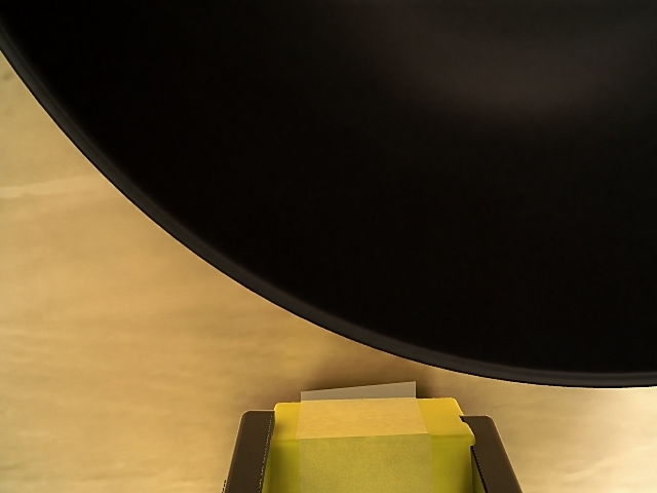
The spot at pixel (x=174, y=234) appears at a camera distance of 9.5 centimeters.
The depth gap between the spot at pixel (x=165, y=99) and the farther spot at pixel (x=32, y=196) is 5.2 centimeters.
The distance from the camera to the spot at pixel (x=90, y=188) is 16.2 centimeters.
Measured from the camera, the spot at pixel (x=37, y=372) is 17.6 centimeters away.
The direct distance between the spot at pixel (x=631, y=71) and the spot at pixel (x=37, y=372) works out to 14.1 centimeters.
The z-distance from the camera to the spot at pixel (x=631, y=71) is 14.5 centimeters.
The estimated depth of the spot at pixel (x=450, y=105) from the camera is 14.5 centimeters.
